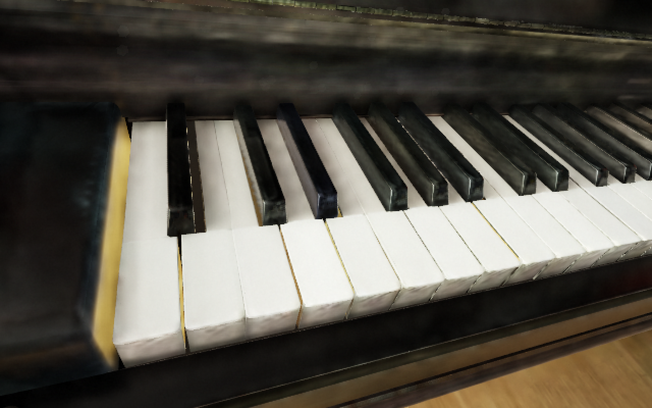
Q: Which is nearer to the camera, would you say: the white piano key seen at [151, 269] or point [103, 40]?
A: the white piano key seen at [151, 269]
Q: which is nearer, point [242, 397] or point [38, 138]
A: point [242, 397]
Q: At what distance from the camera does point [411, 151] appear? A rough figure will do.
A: 0.23 m
